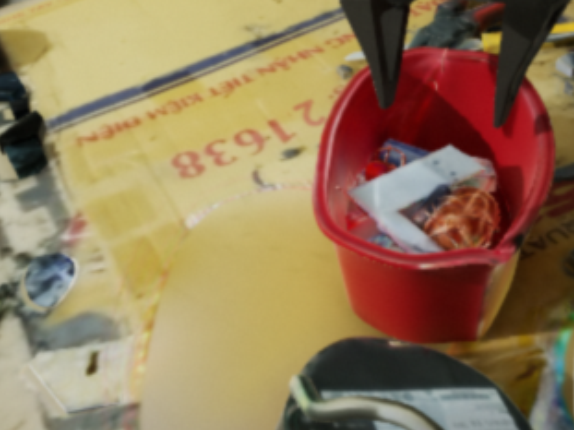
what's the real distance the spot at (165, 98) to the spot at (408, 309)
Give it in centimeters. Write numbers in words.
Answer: thirty-four centimetres
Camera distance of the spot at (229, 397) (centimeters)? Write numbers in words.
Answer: forty-seven centimetres
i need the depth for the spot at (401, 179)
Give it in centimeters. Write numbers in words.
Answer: forty-nine centimetres
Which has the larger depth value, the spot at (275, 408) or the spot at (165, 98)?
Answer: the spot at (165, 98)
